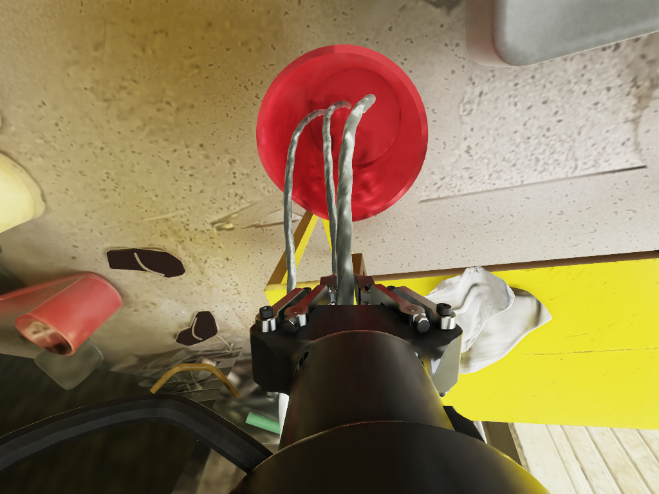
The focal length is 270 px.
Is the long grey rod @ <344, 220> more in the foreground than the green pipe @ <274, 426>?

yes

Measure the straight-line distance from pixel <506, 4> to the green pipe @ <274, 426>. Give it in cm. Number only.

106.8

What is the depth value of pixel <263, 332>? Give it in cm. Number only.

11.6

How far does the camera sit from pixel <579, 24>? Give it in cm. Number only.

40.9

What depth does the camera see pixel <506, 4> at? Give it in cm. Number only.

41.1

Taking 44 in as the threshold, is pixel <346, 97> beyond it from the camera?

no

